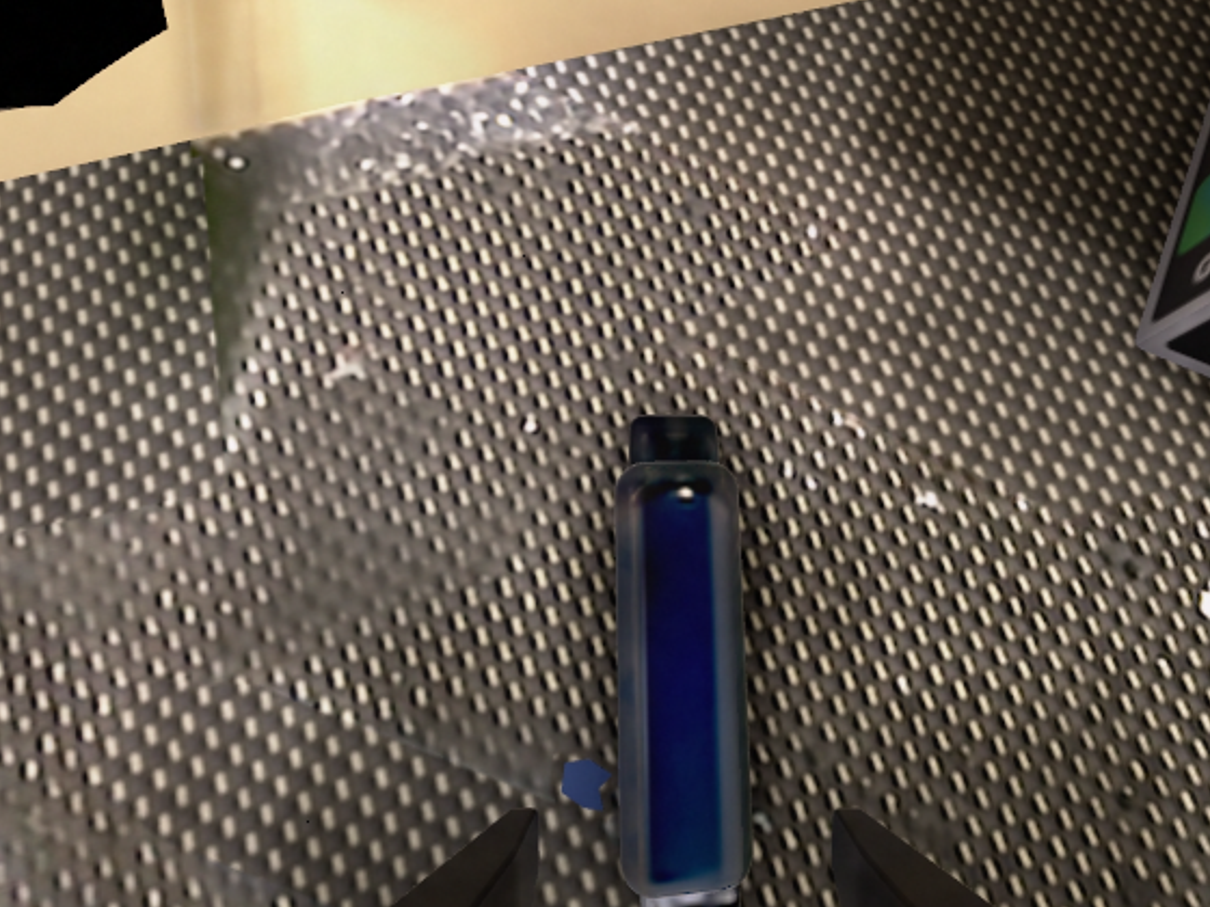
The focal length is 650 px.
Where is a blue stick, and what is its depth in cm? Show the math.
Location: (690, 718)
Endpoints: (617, 680), (745, 676)
Size in pixels = √((745 − 617)² + (680 − 676)²) = 128 px
Actual size ≈ 2.8 cm
Distance from the camera = focal length × actual size / size in pixels = 650 × 2.8 / 128 = 14.2 cm
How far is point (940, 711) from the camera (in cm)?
15.4
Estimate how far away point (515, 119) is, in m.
0.182
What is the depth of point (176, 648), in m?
0.149
